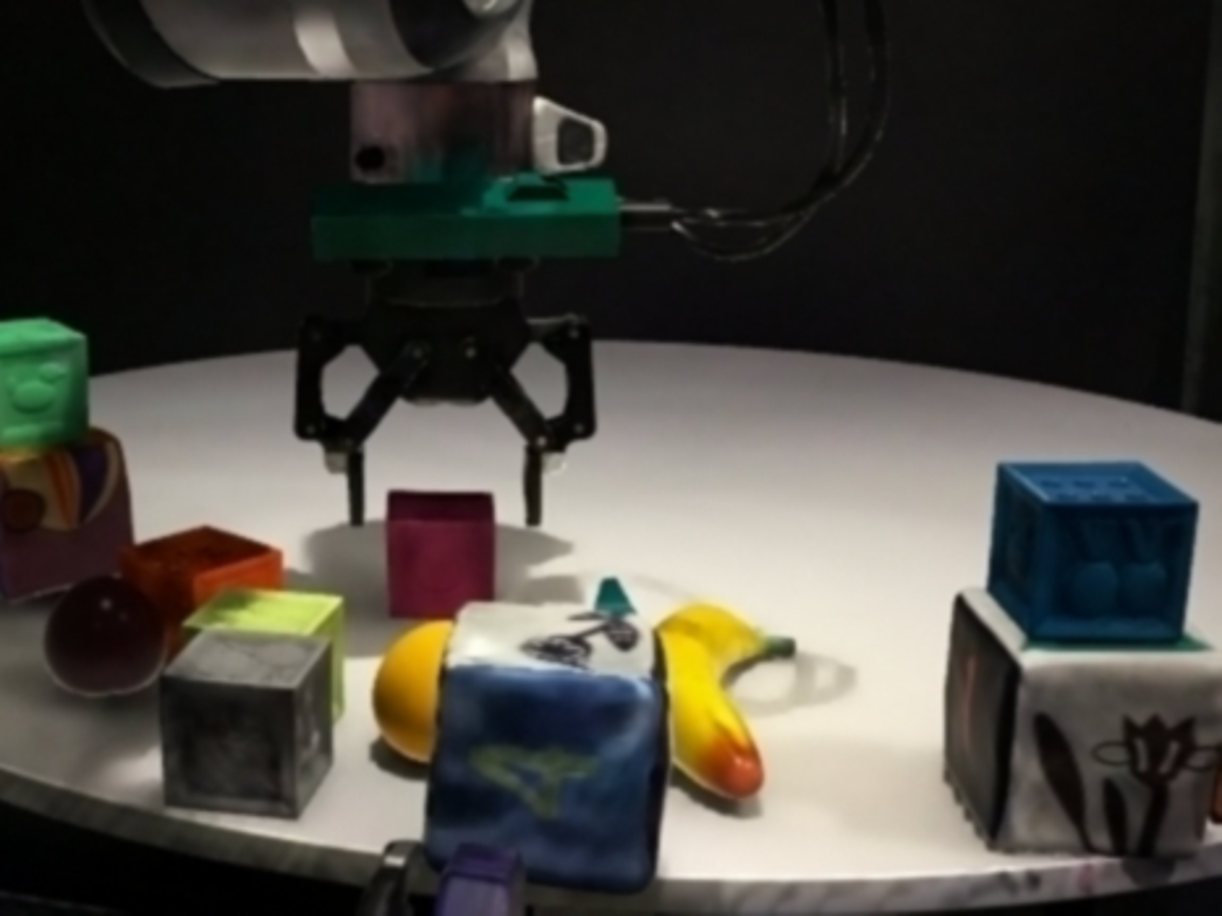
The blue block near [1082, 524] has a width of 8 cm.
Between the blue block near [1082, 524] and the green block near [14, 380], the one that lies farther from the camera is the green block.
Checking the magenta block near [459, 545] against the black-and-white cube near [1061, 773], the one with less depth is the black-and-white cube.
